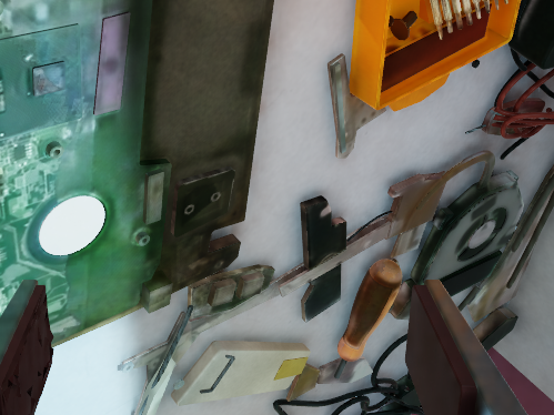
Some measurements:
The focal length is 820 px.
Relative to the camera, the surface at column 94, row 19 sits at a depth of 26.4 centimeters.
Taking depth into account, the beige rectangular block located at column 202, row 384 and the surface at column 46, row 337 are 28.8 centimeters apart.
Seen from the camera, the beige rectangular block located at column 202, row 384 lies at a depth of 46.4 centimeters.
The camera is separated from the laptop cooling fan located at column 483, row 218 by 56.2 centimeters.
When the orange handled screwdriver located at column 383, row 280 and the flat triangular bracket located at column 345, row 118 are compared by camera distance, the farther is the orange handled screwdriver.
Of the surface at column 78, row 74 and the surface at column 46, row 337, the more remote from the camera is the surface at column 78, row 74.
